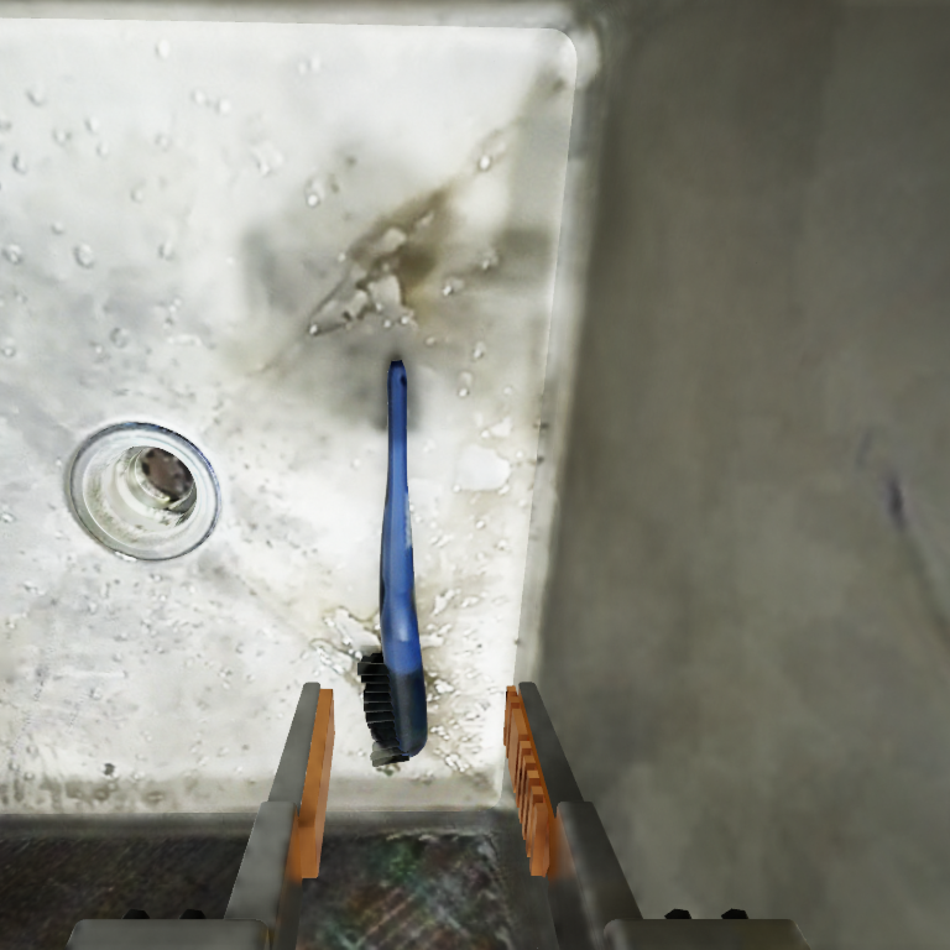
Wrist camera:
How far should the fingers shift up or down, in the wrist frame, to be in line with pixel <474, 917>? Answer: That's 28.9 centimetres down, gripper frame.
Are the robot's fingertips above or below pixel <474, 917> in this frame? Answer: In the frame, the robot's fingertips are above pixel <474, 917>.
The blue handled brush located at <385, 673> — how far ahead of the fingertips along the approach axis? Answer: 21.2 centimetres from the fingertips.
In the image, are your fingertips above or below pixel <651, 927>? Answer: In the image, the fingertips are above pixel <651, 927>.
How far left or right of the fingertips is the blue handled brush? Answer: It's 1.2 centimetres left.
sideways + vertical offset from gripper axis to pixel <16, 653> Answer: Go 24.9 centimetres left and 14.7 centimetres down.
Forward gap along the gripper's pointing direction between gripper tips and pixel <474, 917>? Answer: Around 16.0 centimetres forward.
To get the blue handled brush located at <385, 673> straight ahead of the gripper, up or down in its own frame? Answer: Go down.
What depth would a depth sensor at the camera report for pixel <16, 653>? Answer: Around 42.5 centimetres.
